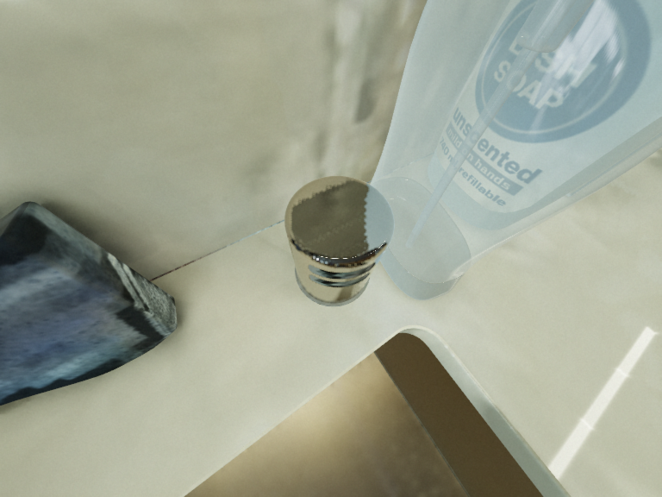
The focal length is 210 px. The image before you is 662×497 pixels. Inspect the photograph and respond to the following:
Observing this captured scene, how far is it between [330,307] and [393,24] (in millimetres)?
129

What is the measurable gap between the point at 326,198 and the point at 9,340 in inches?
4.41

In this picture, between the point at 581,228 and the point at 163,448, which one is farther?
the point at 581,228

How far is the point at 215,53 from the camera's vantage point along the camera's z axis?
63mm

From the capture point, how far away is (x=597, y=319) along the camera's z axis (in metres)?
0.12

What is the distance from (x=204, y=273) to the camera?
0.403 ft

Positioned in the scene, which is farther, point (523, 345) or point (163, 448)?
point (523, 345)

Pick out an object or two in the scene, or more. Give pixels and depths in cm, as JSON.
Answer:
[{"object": "chrome cap", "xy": [331, 260], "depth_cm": 7.0}]

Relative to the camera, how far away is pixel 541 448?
0.09m

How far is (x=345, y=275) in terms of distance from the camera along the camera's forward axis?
7.8 centimetres

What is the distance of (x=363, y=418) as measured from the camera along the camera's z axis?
22.9cm

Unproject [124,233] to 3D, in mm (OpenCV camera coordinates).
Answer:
(-88, -6, 90)

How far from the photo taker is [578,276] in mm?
135

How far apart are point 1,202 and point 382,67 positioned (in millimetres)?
143

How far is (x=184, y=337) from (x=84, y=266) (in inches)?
2.14

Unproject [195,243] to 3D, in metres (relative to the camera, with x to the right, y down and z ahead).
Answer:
(-0.075, -0.003, 0.116)

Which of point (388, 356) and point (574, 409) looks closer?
point (574, 409)

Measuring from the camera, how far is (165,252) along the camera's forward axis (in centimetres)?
11.0
